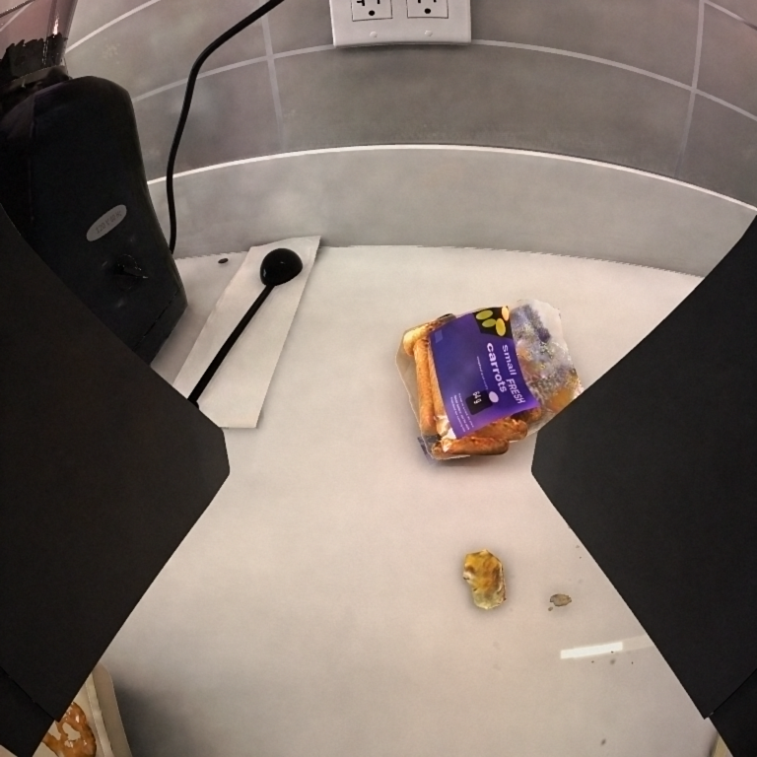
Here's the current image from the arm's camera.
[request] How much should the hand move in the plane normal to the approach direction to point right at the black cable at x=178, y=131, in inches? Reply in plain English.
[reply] To line the gripper up with the black cable at x=178, y=131 in its own frame, it should move 6.6 inches to the left and 6.7 inches up.
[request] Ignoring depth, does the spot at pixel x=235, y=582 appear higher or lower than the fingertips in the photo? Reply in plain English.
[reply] In the photo, the spot at pixel x=235, y=582 appears lower than the fingertips.
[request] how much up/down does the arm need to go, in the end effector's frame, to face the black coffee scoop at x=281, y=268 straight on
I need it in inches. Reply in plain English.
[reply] 1.7 inches up in the wrist view.
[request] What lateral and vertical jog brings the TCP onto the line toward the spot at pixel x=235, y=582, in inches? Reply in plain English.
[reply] Move 2.8 inches to the left and 4.0 inches down.
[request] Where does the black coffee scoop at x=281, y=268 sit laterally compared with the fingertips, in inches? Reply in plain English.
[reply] Maybe 3.5 inches to the left.
